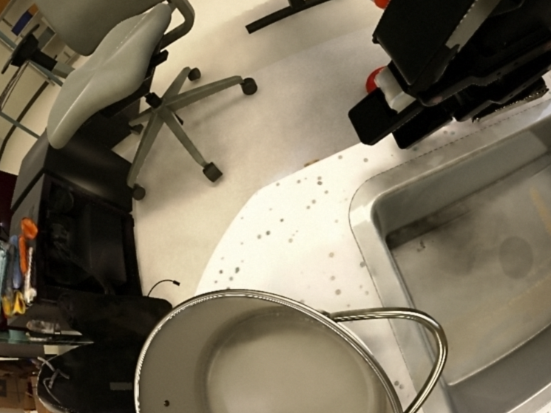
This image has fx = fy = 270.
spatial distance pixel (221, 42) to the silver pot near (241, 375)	153.8 cm
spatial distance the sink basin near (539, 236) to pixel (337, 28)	120.6 cm
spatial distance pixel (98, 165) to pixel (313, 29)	109.9 cm
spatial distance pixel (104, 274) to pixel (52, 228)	23.9 cm
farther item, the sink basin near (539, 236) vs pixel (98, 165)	pixel (98, 165)
